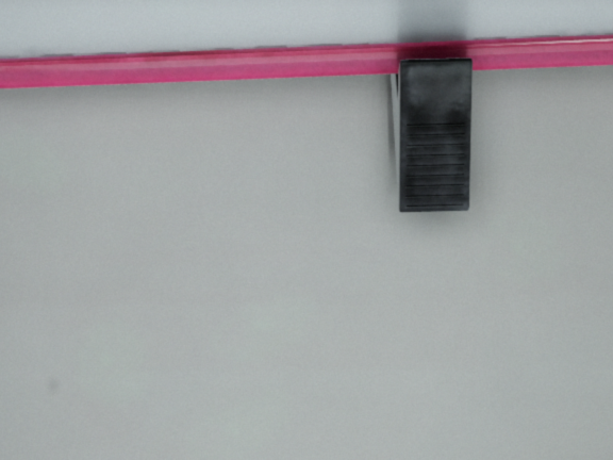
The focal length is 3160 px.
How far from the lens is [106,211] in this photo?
605mm

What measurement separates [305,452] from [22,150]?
0.079 meters

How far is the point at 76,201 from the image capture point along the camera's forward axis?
1.987ft

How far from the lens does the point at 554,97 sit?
0.605m

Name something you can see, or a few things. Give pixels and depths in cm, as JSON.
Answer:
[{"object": "whiteboard stand", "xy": [425, 122], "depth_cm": 57.1}]

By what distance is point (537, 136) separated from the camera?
1.981ft

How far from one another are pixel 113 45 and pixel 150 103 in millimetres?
31

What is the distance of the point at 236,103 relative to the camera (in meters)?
0.607

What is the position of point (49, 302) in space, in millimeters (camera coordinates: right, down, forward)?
(-49, 14, 603)

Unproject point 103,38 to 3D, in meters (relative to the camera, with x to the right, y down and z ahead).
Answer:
(-0.037, -0.035, 0.578)

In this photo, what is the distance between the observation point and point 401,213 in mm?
603

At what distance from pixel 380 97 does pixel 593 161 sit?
0.139 feet

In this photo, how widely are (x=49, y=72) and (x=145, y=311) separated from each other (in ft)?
0.172

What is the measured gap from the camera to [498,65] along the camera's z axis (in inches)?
22.74

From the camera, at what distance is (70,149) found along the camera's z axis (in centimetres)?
60.7
